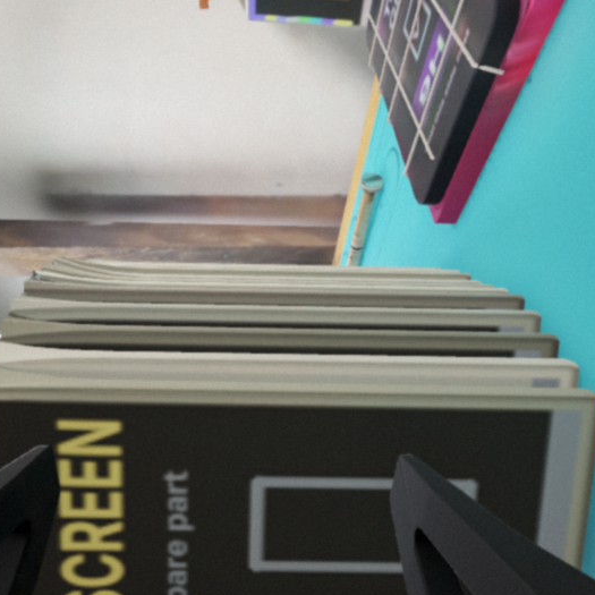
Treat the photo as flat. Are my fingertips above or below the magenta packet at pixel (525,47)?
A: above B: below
B: below
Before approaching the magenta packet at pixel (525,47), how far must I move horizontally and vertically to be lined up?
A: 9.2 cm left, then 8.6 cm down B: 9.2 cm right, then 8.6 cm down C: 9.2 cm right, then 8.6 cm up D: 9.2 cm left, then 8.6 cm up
C: 9.2 cm right, then 8.6 cm up
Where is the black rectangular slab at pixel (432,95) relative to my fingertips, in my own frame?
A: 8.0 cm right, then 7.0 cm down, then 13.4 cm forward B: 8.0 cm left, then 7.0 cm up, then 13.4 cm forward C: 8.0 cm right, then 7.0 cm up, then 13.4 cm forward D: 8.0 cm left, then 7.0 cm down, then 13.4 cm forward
C: 8.0 cm right, then 7.0 cm up, then 13.4 cm forward
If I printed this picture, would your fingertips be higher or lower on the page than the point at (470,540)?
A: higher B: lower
A: higher
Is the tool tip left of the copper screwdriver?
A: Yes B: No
A: Yes
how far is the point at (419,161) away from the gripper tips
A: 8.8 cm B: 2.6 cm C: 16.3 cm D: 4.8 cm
C: 16.3 cm
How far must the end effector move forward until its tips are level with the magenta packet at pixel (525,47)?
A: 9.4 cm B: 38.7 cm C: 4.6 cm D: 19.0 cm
A: 9.4 cm
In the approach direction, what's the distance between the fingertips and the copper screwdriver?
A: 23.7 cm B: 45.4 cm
A: 23.7 cm
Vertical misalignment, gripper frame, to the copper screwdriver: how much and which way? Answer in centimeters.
1.5 cm up
